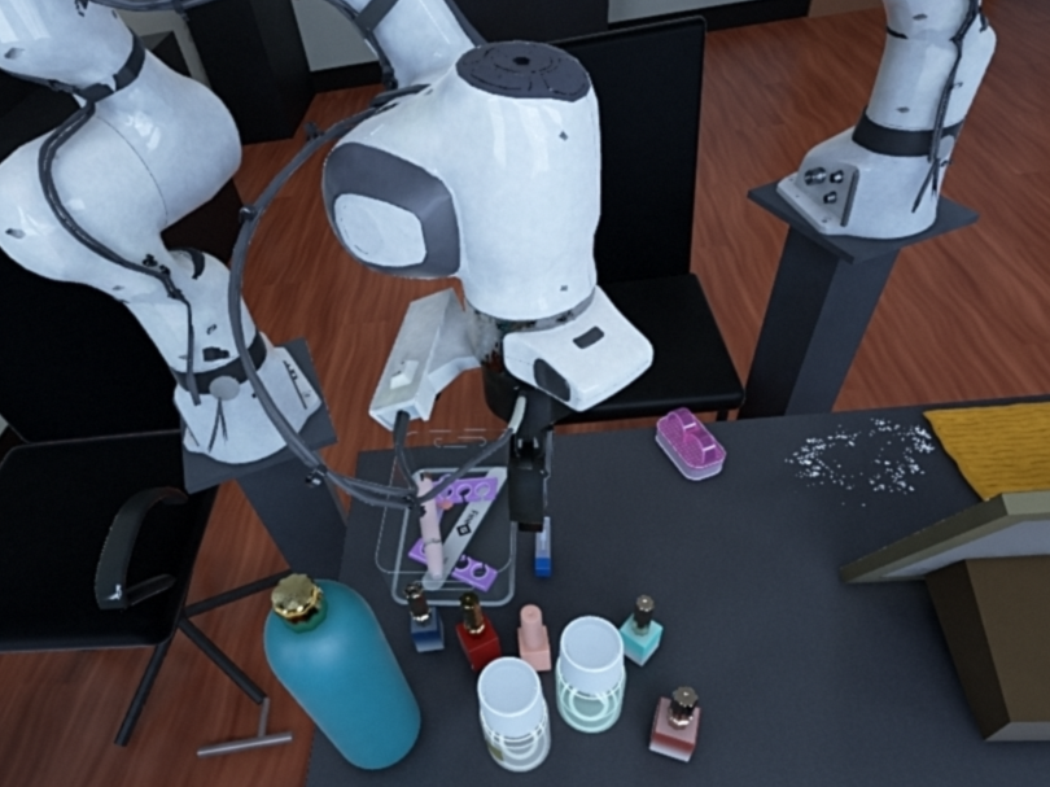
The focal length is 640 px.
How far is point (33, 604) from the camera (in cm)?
102.8
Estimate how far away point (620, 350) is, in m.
0.399
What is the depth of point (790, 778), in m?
0.491
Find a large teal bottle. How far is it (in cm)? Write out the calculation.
Pixel: (363, 682)
Opposite edges: (301, 706), (390, 648)
Apparent size = √((390 − 301)² + (706 − 648)²) = 106 px
Actual size ≈ 7.3 cm
Depth = focal length × actual size / apparent size = 640 × 7.3 / 106 = 44.1 cm
